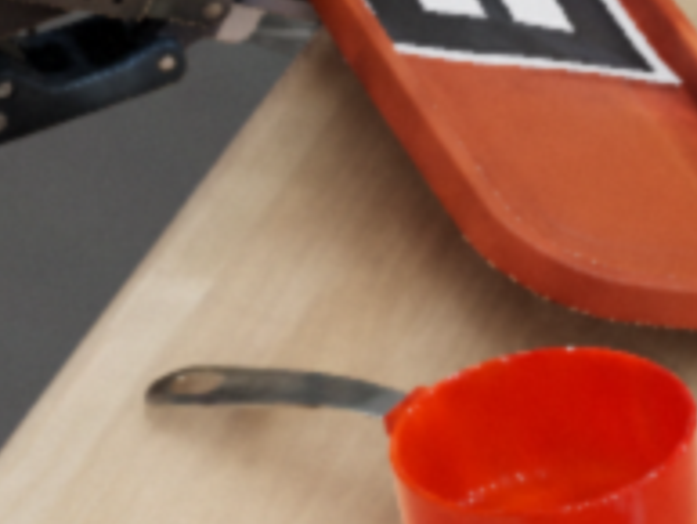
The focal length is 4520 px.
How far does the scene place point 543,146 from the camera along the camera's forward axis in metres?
1.174

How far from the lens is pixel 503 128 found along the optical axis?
3.855 feet

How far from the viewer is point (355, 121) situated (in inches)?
48.27

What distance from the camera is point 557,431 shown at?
3.596ft

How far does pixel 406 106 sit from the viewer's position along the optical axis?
1.149 m

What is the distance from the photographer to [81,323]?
2.717 meters

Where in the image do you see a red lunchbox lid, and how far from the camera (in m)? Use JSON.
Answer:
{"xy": [547, 1], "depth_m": 1.244}

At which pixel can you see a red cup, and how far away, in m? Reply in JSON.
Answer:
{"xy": [612, 514], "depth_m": 1.028}

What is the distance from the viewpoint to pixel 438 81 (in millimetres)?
1186
